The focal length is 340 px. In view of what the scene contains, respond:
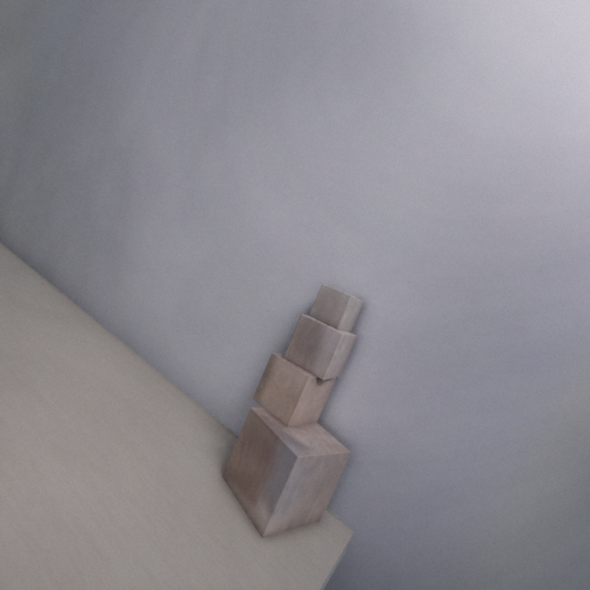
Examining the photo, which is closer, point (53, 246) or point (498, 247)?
point (498, 247)

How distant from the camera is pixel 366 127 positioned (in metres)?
0.42

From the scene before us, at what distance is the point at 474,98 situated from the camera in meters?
0.37

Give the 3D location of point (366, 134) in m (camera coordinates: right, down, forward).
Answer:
(0.089, -0.200, 0.423)

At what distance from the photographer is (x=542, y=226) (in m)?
0.32

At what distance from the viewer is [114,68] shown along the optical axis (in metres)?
0.76

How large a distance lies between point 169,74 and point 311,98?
0.35m

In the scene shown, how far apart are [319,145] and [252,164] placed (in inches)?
4.33

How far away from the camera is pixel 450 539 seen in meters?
0.31

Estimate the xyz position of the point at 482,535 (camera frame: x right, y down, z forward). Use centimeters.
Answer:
(16.6, 21.4, 30.1)

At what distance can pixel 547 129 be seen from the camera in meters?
0.33

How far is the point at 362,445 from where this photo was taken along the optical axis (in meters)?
0.36

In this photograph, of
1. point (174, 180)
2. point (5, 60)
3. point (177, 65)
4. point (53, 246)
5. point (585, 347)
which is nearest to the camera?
point (585, 347)

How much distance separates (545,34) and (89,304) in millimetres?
774

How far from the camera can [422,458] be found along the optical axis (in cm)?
33.4

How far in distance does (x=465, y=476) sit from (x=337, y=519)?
0.14m

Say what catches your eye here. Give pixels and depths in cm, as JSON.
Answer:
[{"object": "wooden block", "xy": [332, 351], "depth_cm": 34.0}]

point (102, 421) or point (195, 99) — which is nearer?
point (102, 421)
